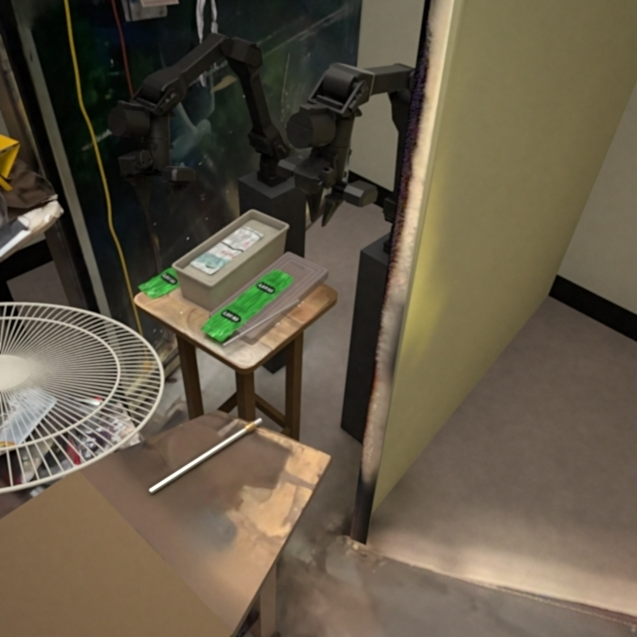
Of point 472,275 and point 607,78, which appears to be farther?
point 607,78

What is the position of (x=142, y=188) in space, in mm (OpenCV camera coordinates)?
(-395, -292, 1362)

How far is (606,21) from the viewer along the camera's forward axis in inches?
52.57

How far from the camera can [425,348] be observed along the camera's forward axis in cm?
139.2

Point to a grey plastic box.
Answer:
(238, 272)

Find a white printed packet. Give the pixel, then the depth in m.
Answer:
(237, 241), 1.374 m

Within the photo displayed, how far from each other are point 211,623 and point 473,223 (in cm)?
88.5

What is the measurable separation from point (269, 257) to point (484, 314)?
0.68m

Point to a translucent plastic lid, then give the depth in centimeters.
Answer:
[309, 275], 137.9 centimeters

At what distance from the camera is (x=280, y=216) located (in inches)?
67.89

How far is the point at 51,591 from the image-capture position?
0.73 metres

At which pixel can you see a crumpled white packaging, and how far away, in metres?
(41, 217), 1.235 metres

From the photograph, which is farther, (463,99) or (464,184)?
(464,184)

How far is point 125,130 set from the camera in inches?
47.67

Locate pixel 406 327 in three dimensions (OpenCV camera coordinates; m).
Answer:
(0.175, 0.017, 1.208)

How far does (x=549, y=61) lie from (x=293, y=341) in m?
0.79

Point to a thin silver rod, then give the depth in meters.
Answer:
(154, 488), 0.829 meters

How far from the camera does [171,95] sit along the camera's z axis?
1248 mm

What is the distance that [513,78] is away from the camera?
1.04 meters

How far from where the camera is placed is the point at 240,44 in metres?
1.35

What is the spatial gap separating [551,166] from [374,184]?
4.720 ft
